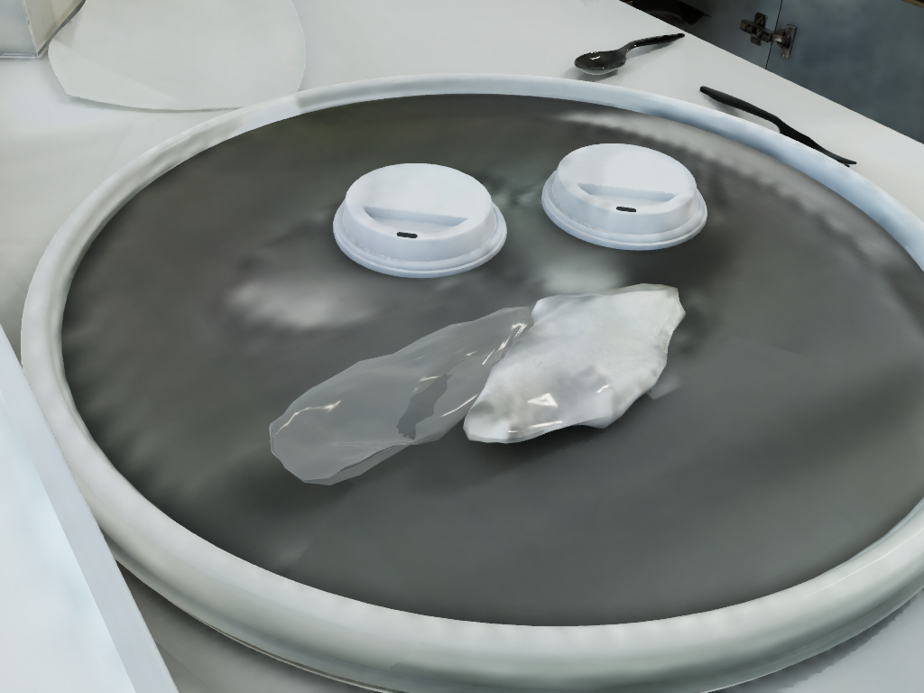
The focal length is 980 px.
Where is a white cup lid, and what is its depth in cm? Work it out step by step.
Pixel: (633, 209)
Endpoints: (544, 185), (706, 208)
Size in pixels = √((706 - 544)² + (208 - 185)²) = 164 px
Physical size ≈ 8.9 cm
Distance = focal length × physical size / size in pixels = 980 × 8.9 / 164 = 53.2 cm
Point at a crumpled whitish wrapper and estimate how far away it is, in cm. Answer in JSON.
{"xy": [571, 379], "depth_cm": 39.5}
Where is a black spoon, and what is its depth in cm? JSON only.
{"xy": [612, 62], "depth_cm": 74.8}
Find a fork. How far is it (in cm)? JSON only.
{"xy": [737, 103], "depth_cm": 68.6}
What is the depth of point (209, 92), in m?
0.685
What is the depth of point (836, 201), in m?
0.554
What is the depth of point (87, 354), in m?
0.426
